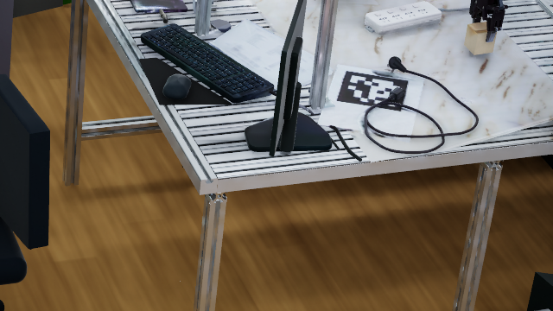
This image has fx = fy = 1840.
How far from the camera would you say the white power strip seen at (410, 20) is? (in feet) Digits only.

15.7

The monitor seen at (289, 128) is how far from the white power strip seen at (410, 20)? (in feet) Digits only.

2.5

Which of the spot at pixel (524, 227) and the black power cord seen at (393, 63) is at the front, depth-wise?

black power cord seen at (393, 63)

